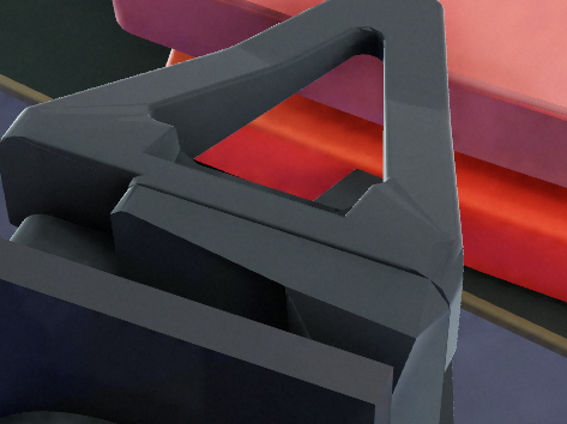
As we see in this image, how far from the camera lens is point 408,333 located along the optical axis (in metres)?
0.22

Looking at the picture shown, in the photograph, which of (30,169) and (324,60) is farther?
(324,60)

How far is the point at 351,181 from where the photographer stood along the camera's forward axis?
0.32m

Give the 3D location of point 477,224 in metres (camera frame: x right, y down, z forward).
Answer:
(0.035, 0.002, 0.314)

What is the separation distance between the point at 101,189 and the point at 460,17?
85 mm

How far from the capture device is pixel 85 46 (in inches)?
14.46

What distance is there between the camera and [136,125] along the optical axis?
243 millimetres

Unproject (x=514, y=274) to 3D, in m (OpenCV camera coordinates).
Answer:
(0.043, 0.012, 0.321)

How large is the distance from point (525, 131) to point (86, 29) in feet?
0.38

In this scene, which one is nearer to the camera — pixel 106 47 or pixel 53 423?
pixel 53 423

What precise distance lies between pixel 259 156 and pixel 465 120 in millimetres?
51

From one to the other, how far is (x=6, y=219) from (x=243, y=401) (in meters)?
1.15

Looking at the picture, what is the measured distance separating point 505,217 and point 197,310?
11.5cm

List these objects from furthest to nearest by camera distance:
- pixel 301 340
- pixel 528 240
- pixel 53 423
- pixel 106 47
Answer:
pixel 106 47
pixel 528 240
pixel 53 423
pixel 301 340

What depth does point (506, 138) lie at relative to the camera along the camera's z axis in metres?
0.29

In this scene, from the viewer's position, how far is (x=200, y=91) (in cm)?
25.7

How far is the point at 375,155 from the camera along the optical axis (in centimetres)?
31.9

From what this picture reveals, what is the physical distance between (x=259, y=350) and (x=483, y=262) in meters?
0.13

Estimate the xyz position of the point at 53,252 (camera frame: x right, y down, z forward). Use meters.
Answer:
(-0.032, 0.006, 0.242)

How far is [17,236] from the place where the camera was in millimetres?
246

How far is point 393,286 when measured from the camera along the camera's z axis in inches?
8.69

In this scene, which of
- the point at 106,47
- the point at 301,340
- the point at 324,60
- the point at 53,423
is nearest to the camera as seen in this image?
the point at 301,340
